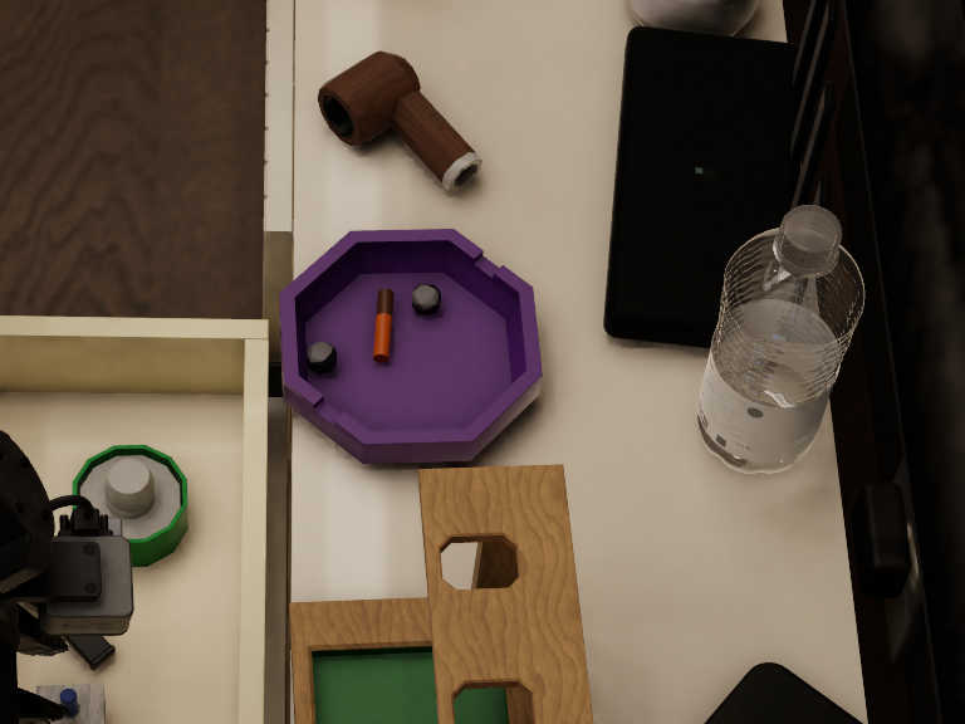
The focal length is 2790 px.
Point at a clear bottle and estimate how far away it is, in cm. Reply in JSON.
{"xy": [793, 332], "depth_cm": 137.6}
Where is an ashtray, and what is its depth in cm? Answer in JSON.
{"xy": [475, 372], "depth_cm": 151.3}
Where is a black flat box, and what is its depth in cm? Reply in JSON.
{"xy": [694, 143], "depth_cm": 158.5}
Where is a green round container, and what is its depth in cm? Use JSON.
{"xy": [140, 556], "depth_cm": 156.0}
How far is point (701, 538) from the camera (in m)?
1.473
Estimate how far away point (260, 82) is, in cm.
217.1
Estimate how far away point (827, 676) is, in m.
1.433
